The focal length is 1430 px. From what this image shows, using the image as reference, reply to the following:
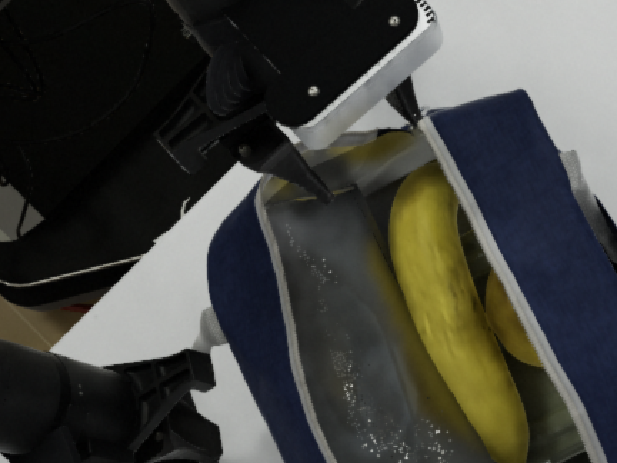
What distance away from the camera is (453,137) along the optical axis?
75.1 cm

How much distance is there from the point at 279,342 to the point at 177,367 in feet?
0.231

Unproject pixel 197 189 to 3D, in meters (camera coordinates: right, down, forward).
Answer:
(-0.122, -0.046, 1.593)

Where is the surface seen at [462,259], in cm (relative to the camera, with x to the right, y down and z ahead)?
(8.9, 1.6, 82.8)

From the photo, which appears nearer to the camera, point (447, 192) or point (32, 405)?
point (32, 405)

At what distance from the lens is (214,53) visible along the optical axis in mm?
623

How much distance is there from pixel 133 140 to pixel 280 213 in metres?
0.820

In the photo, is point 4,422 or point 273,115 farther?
point 4,422

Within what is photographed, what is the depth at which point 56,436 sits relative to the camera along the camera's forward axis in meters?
0.751

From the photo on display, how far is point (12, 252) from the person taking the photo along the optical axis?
1607 mm

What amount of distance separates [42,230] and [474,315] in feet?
2.891

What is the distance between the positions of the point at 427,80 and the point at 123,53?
622 millimetres

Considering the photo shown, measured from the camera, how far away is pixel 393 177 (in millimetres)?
926

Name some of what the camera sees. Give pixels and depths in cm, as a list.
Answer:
- yellow banana (419, 222): 83.3 cm

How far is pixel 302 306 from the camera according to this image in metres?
0.800

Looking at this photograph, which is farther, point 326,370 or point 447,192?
point 447,192

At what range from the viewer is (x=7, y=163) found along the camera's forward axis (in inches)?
58.72

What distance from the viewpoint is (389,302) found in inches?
32.45
